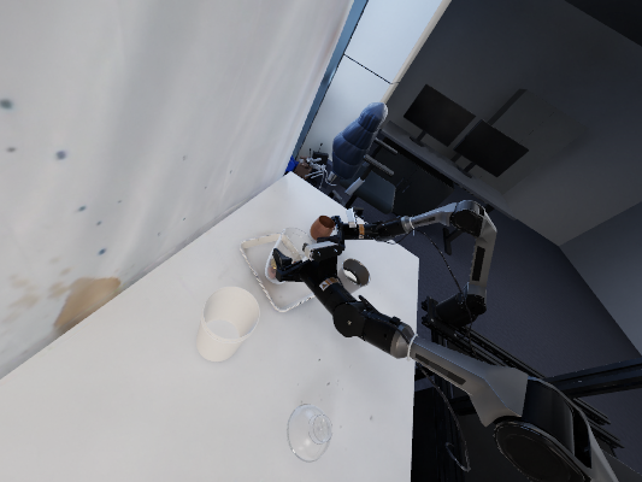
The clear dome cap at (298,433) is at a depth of 414 mm.
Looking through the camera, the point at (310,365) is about 547 mm away.
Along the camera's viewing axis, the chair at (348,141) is 1760 mm out.
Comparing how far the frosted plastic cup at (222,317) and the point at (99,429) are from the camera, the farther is the frosted plastic cup at (222,317).
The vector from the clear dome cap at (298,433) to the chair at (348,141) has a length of 1734 mm.
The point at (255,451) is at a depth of 401 mm.
